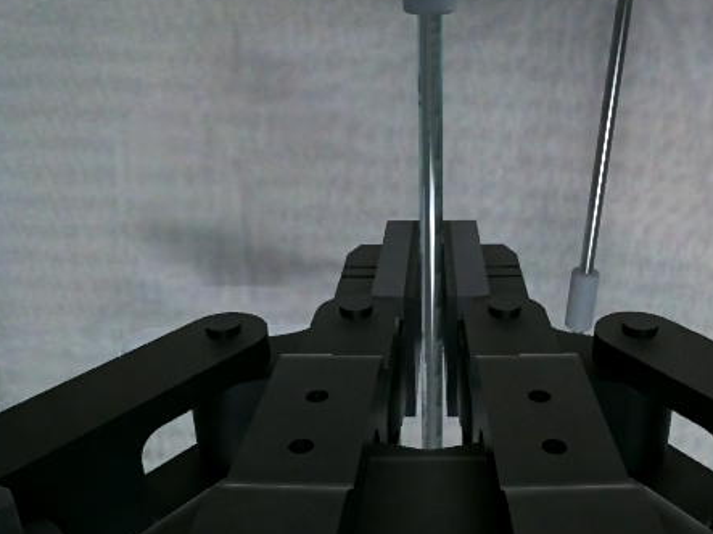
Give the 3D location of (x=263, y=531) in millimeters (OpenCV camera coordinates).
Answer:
(-7, 21, 66)

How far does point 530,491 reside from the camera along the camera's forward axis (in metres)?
0.069

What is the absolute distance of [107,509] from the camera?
0.098 meters

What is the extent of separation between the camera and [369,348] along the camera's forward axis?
0.108 metres

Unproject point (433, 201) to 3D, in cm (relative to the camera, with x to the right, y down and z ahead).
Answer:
(1.4, -1.2, 14.6)

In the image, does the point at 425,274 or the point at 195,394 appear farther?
the point at 425,274

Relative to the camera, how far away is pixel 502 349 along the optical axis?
10.5cm

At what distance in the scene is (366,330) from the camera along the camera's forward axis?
0.112m

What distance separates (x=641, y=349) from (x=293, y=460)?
2.00 inches

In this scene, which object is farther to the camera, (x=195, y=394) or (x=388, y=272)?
(x=388, y=272)

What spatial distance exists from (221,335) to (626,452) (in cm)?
5.8

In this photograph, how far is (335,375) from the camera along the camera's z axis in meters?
0.092

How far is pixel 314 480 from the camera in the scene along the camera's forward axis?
0.247ft

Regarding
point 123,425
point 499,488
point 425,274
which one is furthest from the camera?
point 425,274

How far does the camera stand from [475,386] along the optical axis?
97 mm

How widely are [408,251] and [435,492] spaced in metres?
0.064

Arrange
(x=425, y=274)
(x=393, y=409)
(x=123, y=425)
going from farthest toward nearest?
(x=425, y=274) > (x=393, y=409) > (x=123, y=425)

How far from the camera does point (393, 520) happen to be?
0.257ft

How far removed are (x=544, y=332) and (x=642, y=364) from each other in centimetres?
1.4

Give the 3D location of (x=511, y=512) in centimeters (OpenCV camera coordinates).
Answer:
(1.3, 2.0, 6.6)

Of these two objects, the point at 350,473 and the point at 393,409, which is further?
the point at 393,409

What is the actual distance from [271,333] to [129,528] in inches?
6.67
